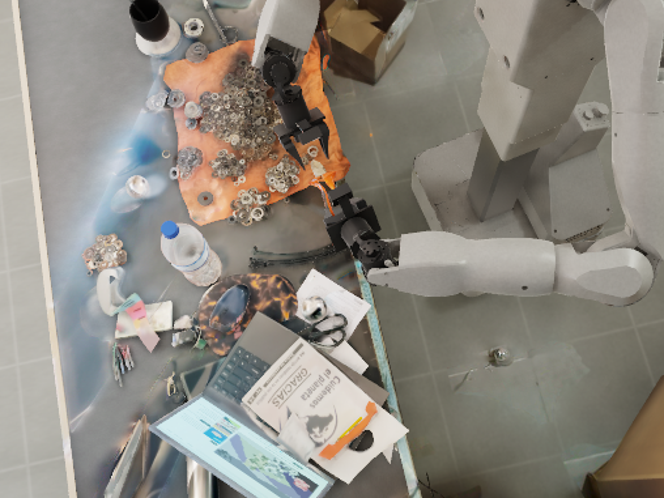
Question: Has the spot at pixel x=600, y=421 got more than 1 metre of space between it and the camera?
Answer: Yes

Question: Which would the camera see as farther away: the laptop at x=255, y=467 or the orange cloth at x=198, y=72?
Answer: The orange cloth

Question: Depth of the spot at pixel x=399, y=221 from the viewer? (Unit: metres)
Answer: 2.81 metres

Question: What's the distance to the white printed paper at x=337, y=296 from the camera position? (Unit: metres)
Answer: 1.64 metres

